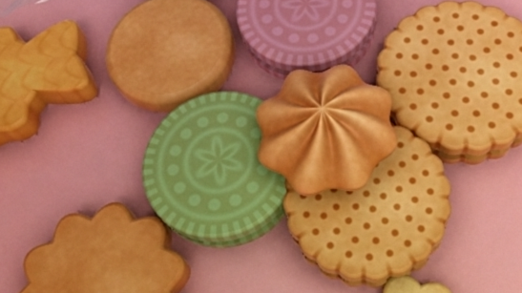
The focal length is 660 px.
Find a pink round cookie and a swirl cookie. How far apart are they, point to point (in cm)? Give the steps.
Pink round cookie: at (289, 19), depth ≈ 18.7 cm
Swirl cookie: at (340, 151), depth ≈ 15.6 cm
Gap in the image plane ≈ 3.7 cm
Depth gap = 18.7 - 15.6 = 3.1 cm
Distance = √(gap in the image plane² + depth gap²) = √(3.7² + 3.1²) = 4.8 cm
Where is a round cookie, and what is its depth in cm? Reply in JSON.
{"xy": [454, 72], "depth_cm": 17.5}
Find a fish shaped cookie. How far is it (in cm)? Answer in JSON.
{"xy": [23, 81], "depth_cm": 18.7}
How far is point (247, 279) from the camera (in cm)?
16.6
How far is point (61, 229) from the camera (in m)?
0.167
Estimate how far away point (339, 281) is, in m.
0.164
